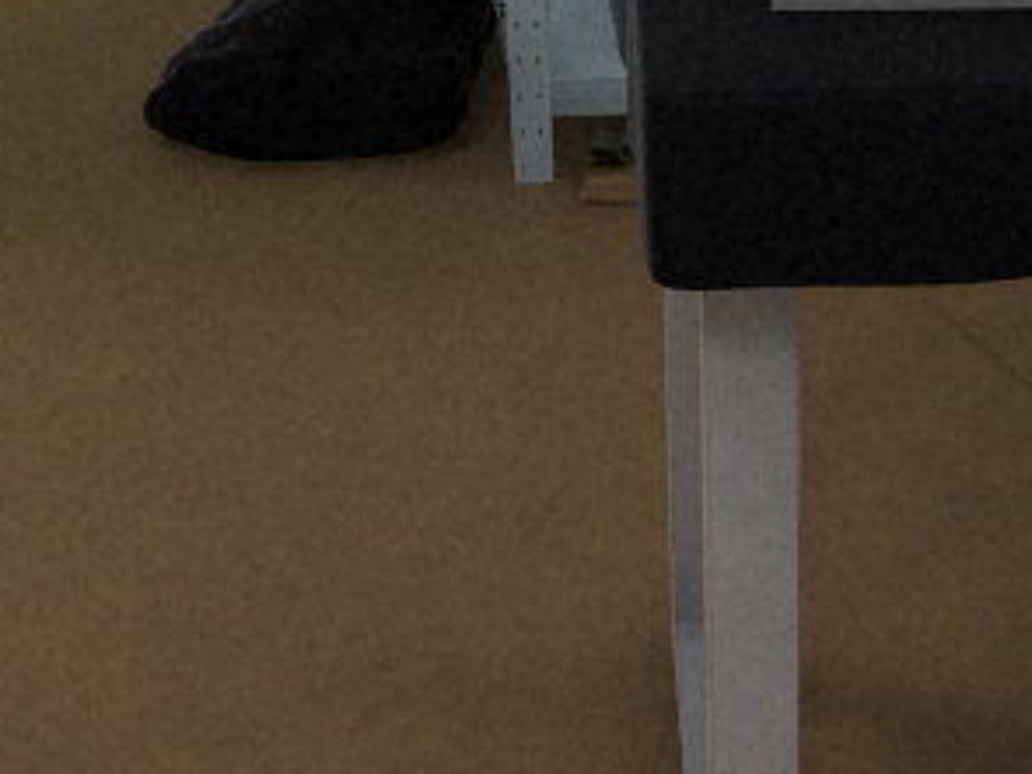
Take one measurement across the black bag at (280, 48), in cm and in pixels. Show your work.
Physical size ≈ 49.4 cm
Opposite edges: (164, 61), (496, 24)
Size in pixels = √((496 − 164)² + (61 − 24)²) = 334 px
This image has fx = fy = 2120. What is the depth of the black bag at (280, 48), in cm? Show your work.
Depth = focal length × physical size ÷ size in pixels = 2120 × 49.4 ÷ 334 = 313.6 cm
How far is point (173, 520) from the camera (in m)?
2.092
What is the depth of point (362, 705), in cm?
180.7
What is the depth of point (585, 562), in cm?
199.8
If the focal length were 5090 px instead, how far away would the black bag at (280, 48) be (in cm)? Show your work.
Depth = focal length × physical size ÷ size in pixels = 5090 × 49.4 ÷ 334 = 752.8 cm
